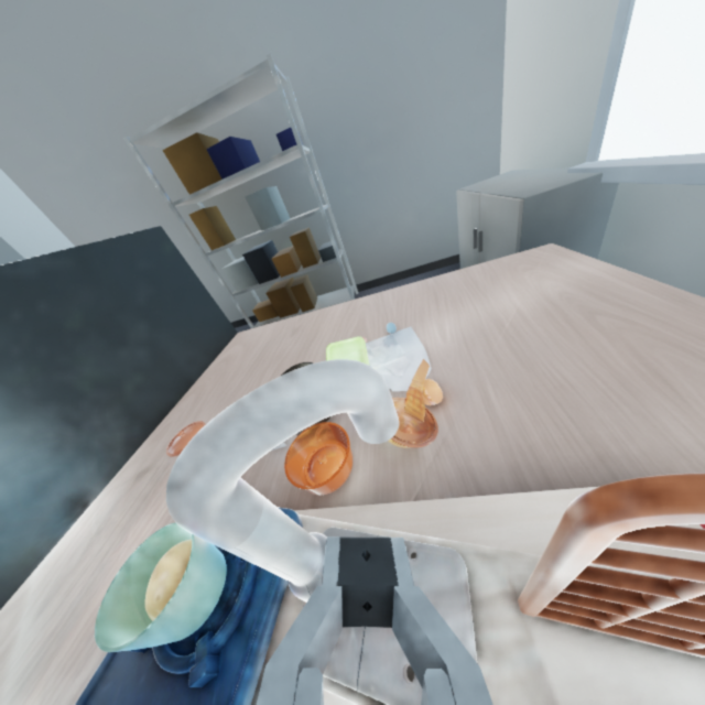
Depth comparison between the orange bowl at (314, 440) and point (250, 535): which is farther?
The orange bowl at (314, 440) is farther.
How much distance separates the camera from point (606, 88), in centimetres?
103.7 cm, roughly.
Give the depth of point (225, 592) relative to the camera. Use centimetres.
Its depth is about 15.6 cm.
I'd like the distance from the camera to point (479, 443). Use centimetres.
I'd say 29.6 cm.
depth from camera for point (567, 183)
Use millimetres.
That's 1092 mm.
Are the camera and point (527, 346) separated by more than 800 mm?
nope
